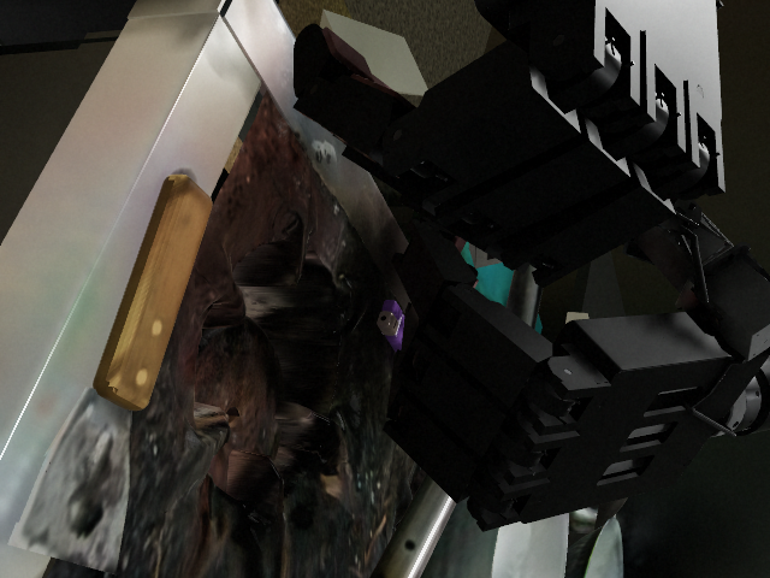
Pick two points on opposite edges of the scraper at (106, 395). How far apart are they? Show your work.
Physical size ≈ 18.0 cm
Edges: (61, 559), (169, 175)
Size in pixels = sqrt((169 - 61)^2 + (559 - 175)^2) = 399 px
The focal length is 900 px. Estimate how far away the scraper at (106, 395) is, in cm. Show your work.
Distance from the camera = focal length * physical size / size in pixels = 900 * 18.0 / 399 = 40.6 cm
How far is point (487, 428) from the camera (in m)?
0.429
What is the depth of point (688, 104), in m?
0.303
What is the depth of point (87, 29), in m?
0.884
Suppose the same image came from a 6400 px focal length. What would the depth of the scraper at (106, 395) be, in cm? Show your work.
Distance from the camera = focal length * physical size / size in pixels = 6400 * 18.0 / 399 = 288.7 cm
